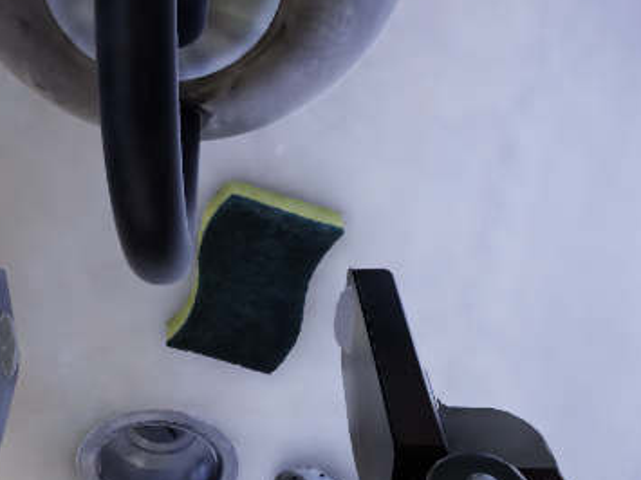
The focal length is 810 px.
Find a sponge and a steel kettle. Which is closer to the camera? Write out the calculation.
Sponge: pixel (248, 314), depth ≈ 47.3 cm
Steel kettle: pixel (134, 105), depth ≈ 16.1 cm
Depths: 16.1 < 47.3
Closer to the camera: steel kettle
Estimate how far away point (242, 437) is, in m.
0.565
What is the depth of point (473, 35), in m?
0.406
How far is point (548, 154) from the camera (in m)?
0.417
